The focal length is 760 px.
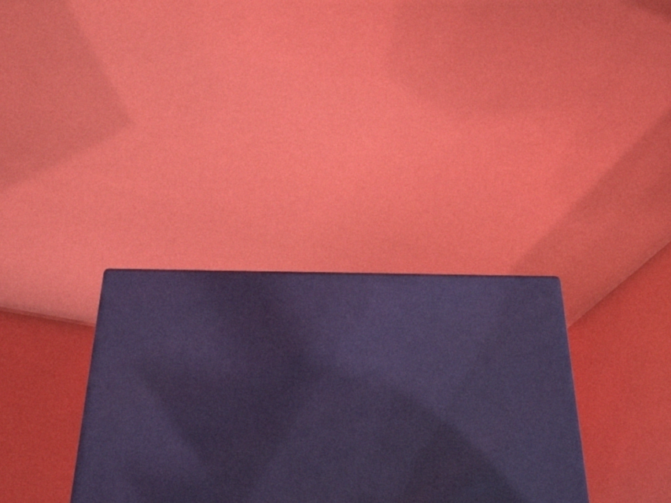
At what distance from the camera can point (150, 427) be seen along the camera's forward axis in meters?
0.088

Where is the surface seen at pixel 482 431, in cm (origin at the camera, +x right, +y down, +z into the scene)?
(1.7, 2.1, 8.9)

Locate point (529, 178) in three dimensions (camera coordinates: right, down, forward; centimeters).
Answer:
(6.6, -2.5, 25.9)

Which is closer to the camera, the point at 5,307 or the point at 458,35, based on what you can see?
the point at 458,35

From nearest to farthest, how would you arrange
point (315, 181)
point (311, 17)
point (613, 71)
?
point (311, 17) → point (613, 71) → point (315, 181)

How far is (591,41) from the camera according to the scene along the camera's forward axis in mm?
217

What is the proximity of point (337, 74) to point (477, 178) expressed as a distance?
2.61 inches

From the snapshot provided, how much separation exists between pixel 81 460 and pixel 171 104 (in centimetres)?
15.4

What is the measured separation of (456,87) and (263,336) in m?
0.153

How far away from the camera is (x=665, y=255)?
29.2 cm

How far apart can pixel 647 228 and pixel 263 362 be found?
0.231m

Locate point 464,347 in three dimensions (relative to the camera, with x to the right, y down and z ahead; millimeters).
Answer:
(16, 12, 93)

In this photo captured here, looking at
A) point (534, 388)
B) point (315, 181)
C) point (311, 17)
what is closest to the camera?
point (534, 388)

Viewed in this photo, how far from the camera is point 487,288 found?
0.096 metres

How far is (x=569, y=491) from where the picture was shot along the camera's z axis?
86mm

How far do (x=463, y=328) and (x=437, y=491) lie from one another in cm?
2.0

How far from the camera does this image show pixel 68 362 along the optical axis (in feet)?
0.966

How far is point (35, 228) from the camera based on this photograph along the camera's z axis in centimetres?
26.1

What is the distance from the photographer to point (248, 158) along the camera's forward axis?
242mm

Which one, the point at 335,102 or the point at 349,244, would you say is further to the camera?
the point at 349,244

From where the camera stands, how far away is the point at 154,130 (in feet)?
0.757

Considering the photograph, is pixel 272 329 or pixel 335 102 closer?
pixel 272 329
